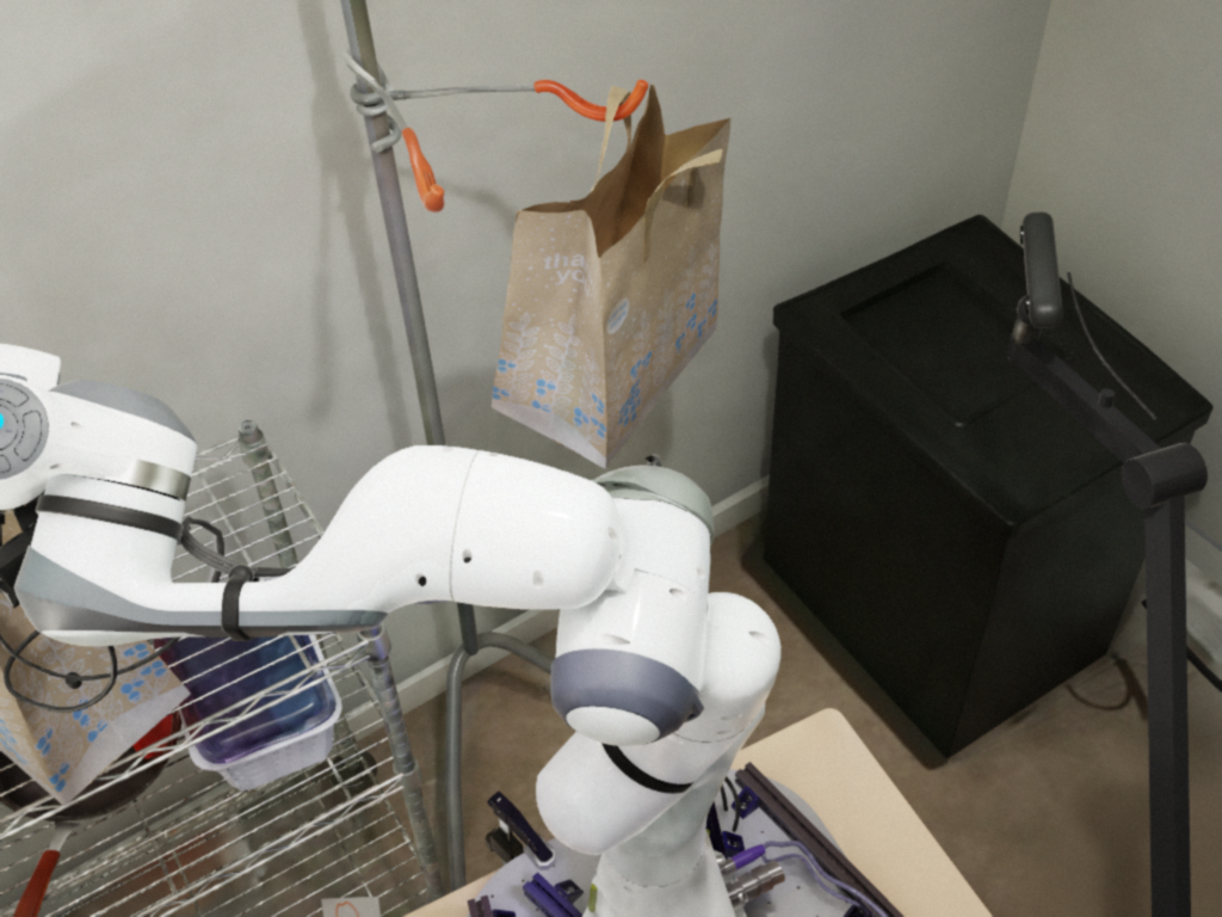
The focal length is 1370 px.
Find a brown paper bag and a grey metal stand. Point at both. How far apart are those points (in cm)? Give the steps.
Brown paper bag: pixel (565, 368), depth ~ 167.6 cm
Grey metal stand: pixel (362, 93), depth ~ 158.7 cm
Gap across the image ~ 38.9 cm
Depth gap = 167.6 - 158.7 = 8.9 cm
Straight-line distance = sqrt(gap across the image**2 + depth gap**2) = sqrt(38.9**2 + 8.9**2) = 39.9 cm
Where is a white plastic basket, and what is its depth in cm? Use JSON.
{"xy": [285, 751], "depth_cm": 175.3}
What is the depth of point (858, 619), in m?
2.616
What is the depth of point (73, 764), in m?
1.434
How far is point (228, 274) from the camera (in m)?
1.815
